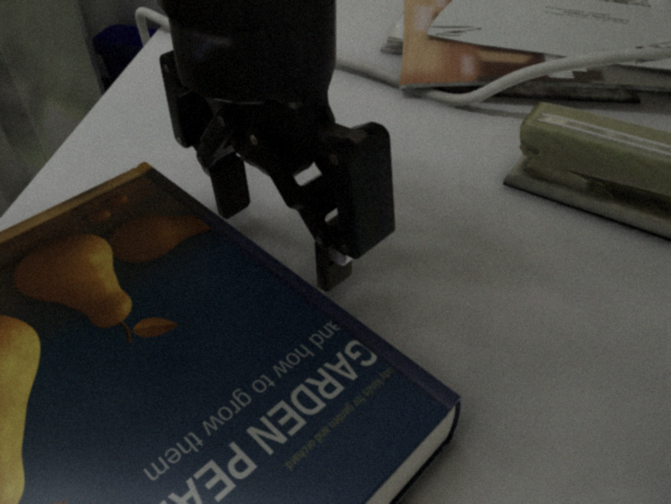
Input: checking depth order, pixel (x=256, y=58) or the white cable located at (x=446, y=98) nearer the camera?
Output: Pixel (x=256, y=58).
Input: Is it pixel (x=438, y=82) or pixel (x=562, y=266) that's farther from the camera?
Output: Pixel (x=438, y=82).
Input: Verify: pixel (x=449, y=468) has smaller depth from the camera than pixel (x=338, y=269).
Output: Yes.
Input: What's the z-distance of pixel (x=180, y=307) from the camera, in cm? No need to be exact.
Output: 26 centimetres.
Input: What depth would a depth sensor at the camera report for pixel (x=52, y=365), in cm? No need to be exact.
Output: 24 centimetres.
Input: Now find how far the white cable located at (x=446, y=98) is from pixel (x=338, y=269). [cm] No need to be exact.
Output: 24 centimetres.
